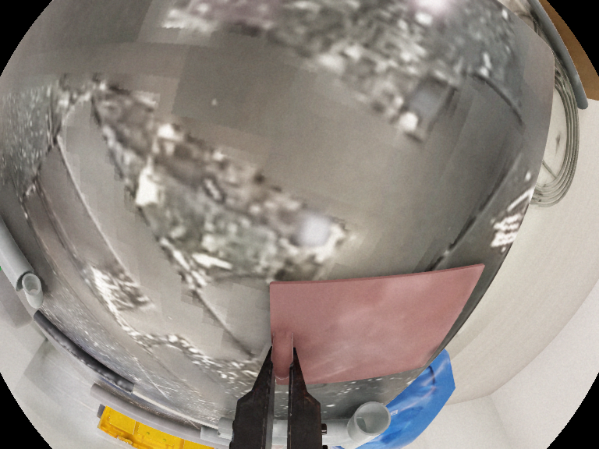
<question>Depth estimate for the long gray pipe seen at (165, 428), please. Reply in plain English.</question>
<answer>Roughly 21.1 cm from the viewpoint.</answer>
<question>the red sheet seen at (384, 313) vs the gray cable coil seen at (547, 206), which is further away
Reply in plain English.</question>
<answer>The gray cable coil, by depth.</answer>
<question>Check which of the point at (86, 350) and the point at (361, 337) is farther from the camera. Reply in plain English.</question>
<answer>Looks like the point at (86, 350).</answer>
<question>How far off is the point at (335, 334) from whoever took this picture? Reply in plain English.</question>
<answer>About 9.8 cm.</answer>
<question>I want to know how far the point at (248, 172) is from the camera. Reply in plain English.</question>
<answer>Depth: 6.7 cm.</answer>
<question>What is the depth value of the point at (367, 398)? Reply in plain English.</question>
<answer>I'd estimate 15.2 cm.</answer>
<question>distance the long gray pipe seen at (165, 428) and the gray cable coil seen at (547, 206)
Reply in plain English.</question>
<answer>It's about 85.7 cm.</answer>
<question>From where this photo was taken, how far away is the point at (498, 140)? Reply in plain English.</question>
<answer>6.0 cm, roughly.</answer>
